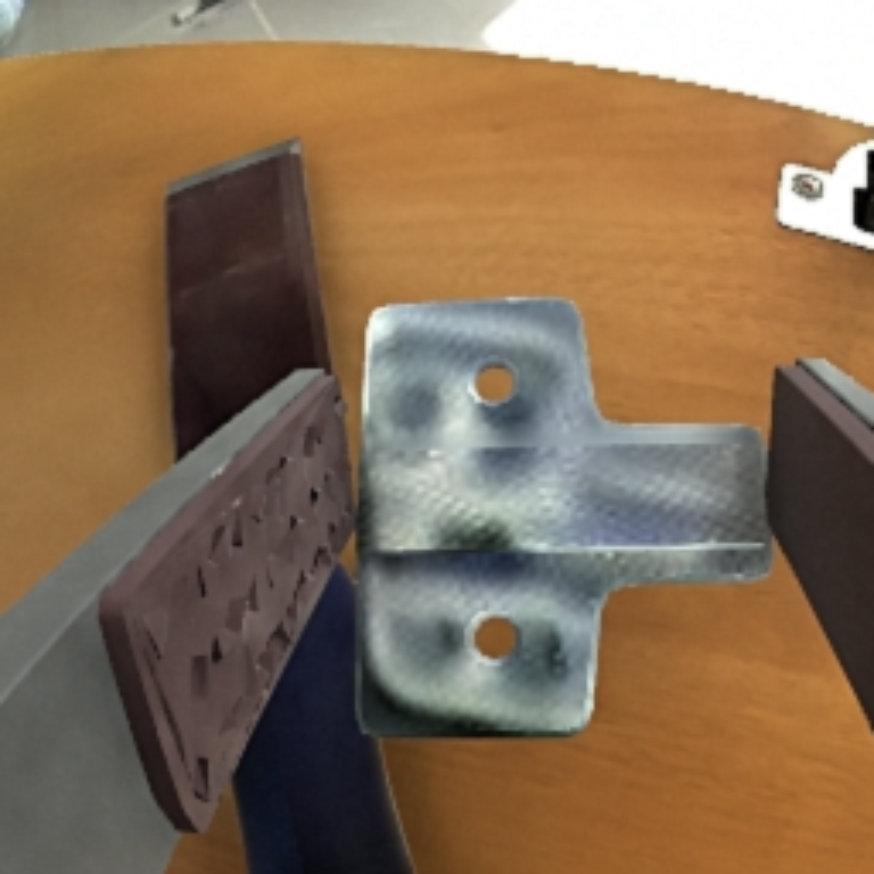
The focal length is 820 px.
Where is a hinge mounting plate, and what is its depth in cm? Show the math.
Pixel: (445, 534)
Endpoints: (565, 301), (565, 737)
Apparent size = 737 − 301 = 436 px
Real size ≈ 5.5 cm
Depth = focal length × real size / apparent size = 820 × 5.5 / 436 = 10.3 cm
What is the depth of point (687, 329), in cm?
17.6
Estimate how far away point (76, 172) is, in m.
0.192
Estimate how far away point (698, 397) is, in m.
0.173
